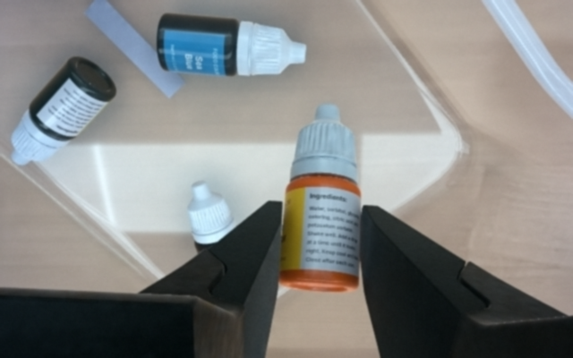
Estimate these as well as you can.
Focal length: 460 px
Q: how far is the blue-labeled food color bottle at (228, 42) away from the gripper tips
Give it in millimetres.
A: 67 mm from the fingertips.
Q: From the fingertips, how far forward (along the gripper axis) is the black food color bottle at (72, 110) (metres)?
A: Still 0.051 m.
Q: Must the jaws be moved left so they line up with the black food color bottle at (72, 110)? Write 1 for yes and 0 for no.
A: 1
